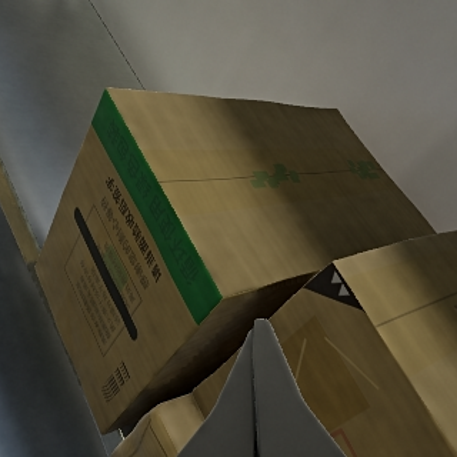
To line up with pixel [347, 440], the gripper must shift right.
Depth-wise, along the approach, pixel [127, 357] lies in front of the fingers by 12 cm.
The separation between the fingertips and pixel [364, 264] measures 11 cm.
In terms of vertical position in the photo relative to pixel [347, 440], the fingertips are further up.
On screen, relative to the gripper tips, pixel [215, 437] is lower.
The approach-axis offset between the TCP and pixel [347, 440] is 4 cm.
